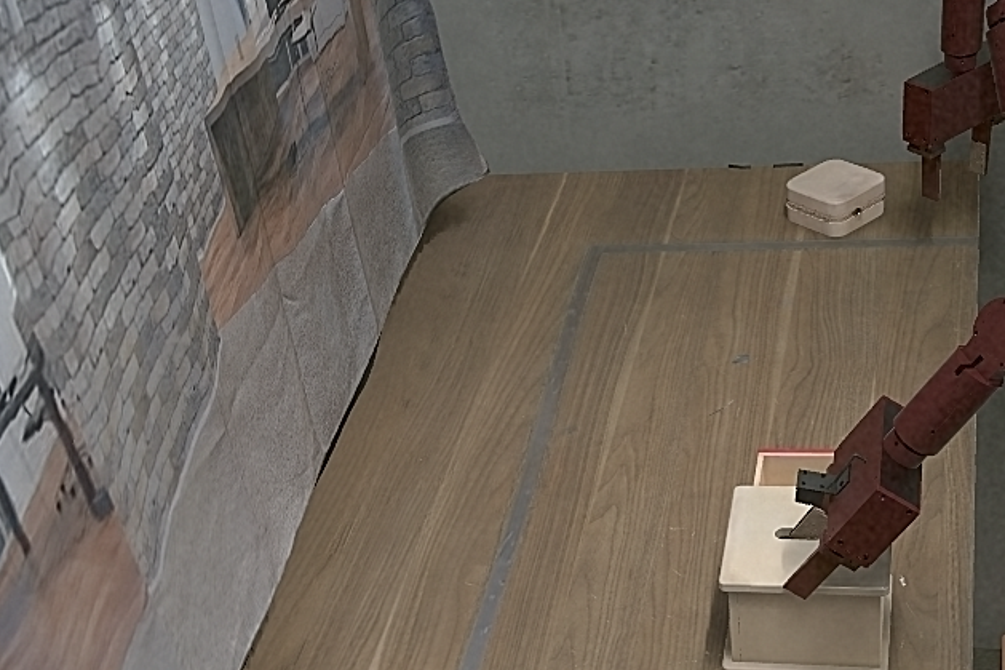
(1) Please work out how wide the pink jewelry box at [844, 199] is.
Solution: Probably around 12 cm.
